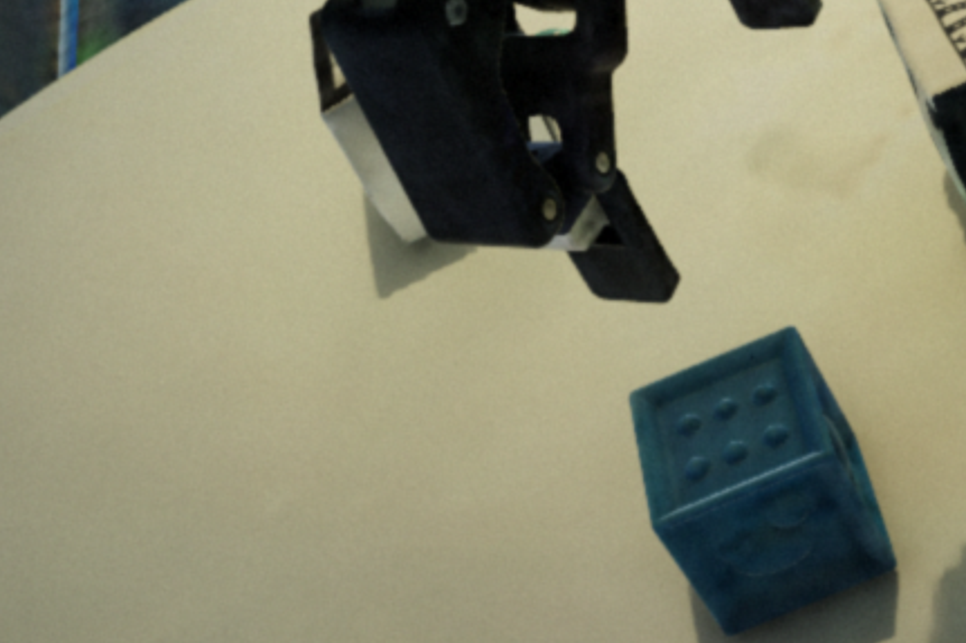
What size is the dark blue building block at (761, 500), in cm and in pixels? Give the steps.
Physical span ≈ 7.6 cm
Endpoints: (704, 360), (804, 605)
Span in the image = sqrt((804 - 704)^2 + (605 - 360)^2) = 265 px
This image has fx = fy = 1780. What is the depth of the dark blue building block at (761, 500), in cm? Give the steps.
Distance from the camera = focal length * physical span / span in the image = 1780 * 7.6 / 265 = 51.0 cm
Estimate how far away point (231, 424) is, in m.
0.69
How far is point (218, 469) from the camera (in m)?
0.67
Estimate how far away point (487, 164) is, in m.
0.34
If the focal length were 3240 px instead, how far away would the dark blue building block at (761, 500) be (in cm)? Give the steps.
Distance from the camera = focal length * physical span / span in the image = 3240 * 7.6 / 265 = 92.9 cm
